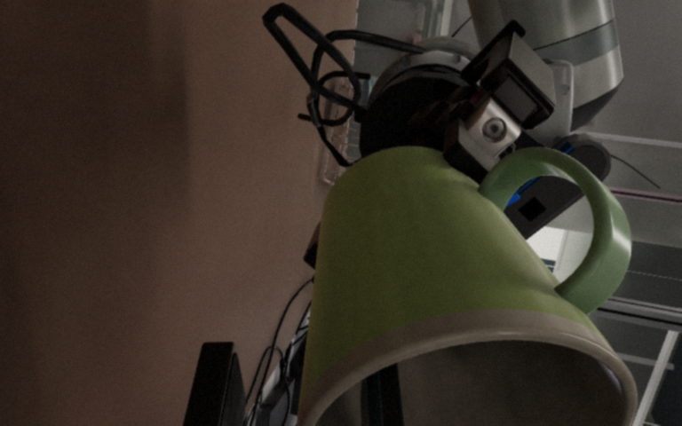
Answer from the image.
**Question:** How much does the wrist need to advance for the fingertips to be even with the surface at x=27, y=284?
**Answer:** The forward offset of the surface at x=27, y=284 from the gripper's fingertips along the gripper's pointing direction is 17.2 cm.

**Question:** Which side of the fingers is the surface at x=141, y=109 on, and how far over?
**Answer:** The left-right offset of the surface at x=141, y=109 with respect to the end effector is 16.2 cm left.

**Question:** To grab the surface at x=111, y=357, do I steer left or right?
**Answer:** To grasp the surface at x=111, y=357, the jaws have to slide left.

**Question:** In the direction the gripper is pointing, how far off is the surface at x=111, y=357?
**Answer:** For the fingertips to be even with the surface at x=111, y=357, the arm must advance 20.6 cm.

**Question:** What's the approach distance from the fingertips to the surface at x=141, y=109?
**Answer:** The surface at x=141, y=109 lies ahead of the gripper tips, along the gripper axis, by 32.7 cm.

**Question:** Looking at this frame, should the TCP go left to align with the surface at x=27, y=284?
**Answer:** Yes

